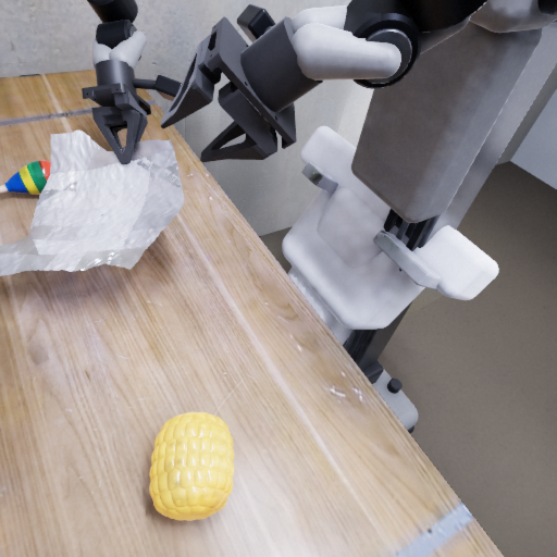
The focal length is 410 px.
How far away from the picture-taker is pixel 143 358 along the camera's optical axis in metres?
0.551

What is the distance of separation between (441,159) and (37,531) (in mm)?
641

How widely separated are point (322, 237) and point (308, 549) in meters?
0.664

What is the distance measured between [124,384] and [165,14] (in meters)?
1.028

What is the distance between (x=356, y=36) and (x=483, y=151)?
1.485ft

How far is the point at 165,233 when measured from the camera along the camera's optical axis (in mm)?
717

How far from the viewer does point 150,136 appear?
916 mm

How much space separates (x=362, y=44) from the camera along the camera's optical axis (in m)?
0.300

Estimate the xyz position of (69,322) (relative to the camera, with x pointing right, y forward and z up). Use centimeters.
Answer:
(-29.5, 57.3, -6.2)

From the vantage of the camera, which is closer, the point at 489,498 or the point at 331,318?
the point at 331,318

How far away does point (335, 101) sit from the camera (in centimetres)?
162.2

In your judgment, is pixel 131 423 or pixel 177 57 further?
pixel 177 57

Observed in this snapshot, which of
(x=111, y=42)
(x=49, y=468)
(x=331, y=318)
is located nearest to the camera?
(x=49, y=468)

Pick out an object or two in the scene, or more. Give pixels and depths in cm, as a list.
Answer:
- crumpled sheet (116, 209): 60.5 cm
- yellow toy (186, 478): 38.3 cm

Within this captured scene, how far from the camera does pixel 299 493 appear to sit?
0.465 meters

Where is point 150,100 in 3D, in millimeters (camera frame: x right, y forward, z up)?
(-322, 1025, 448)

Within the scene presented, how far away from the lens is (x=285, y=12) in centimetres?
126.1

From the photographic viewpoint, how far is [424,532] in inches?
17.89
